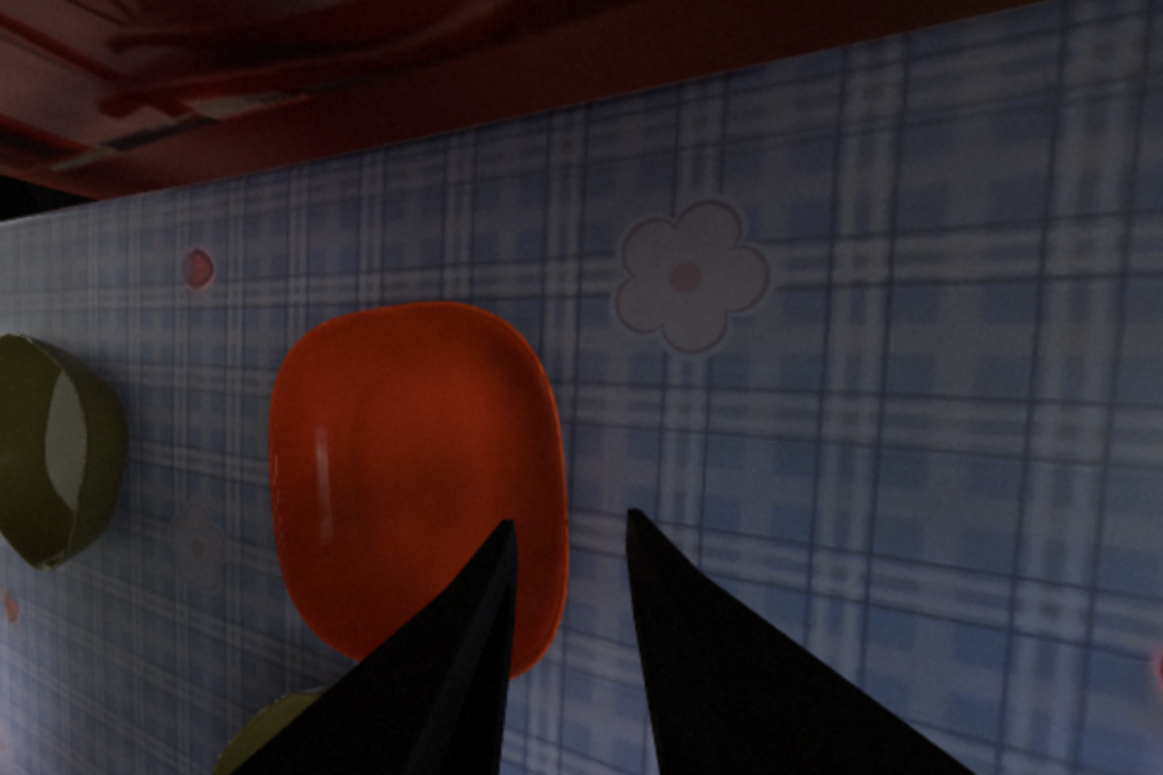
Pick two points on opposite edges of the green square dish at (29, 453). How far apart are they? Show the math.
Real size ≈ 14.9 cm
Opposite edges: (36, 569), (63, 349)
Size in the image = sqrt((63 - 36)^2 + (569 - 349)^2) = 222 px
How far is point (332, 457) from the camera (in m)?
0.213
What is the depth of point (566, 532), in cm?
14.3
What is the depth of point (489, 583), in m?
0.079
